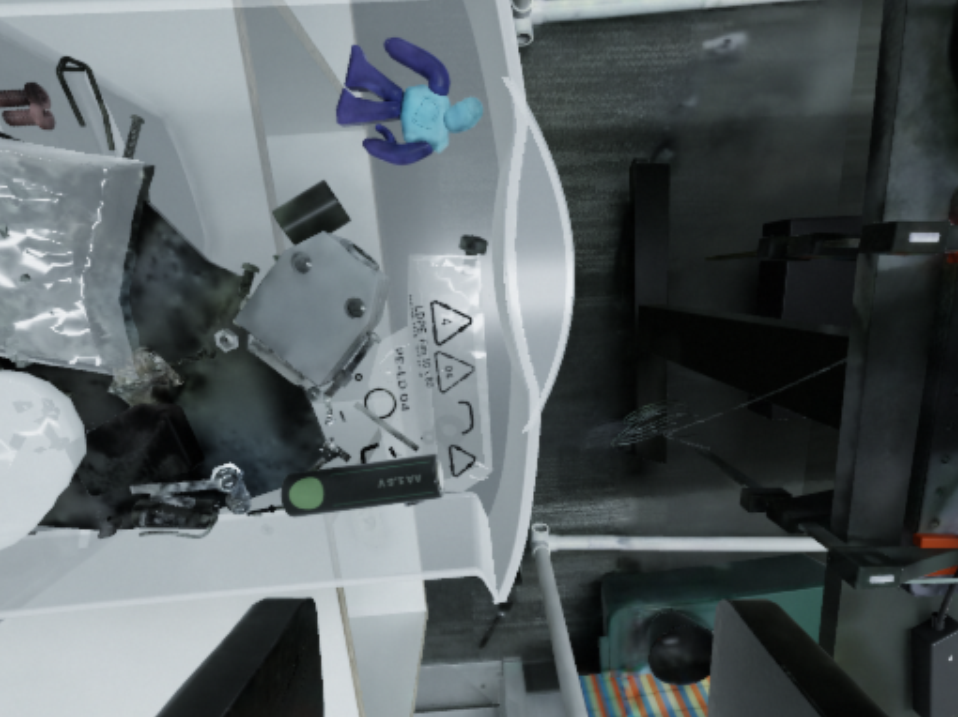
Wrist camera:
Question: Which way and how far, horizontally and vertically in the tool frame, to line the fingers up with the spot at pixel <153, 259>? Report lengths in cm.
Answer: left by 10.1; up by 6.2

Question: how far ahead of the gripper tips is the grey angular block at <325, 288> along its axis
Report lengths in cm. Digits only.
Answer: 6.9

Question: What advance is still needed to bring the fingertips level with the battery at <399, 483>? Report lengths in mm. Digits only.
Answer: 78

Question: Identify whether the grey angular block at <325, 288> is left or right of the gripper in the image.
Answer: left

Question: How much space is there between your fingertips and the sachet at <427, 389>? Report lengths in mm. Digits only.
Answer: 93

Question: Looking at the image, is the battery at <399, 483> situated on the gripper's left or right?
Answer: left

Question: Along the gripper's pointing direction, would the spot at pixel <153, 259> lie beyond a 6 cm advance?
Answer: yes

